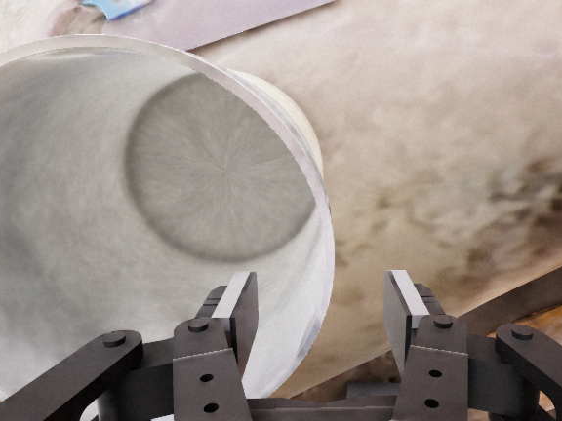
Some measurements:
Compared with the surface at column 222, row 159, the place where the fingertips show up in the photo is lower.
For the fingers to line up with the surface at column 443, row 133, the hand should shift 10.8 centimeters to the right.
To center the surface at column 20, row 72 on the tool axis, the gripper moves 11.6 centimeters to the left and 7.9 centimeters up.
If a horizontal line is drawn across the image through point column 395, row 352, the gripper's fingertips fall above it.
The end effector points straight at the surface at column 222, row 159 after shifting 8.3 centimeters to the left and 2.1 centimeters up.
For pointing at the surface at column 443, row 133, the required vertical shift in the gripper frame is up.
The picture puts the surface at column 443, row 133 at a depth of 38.6 centimeters.
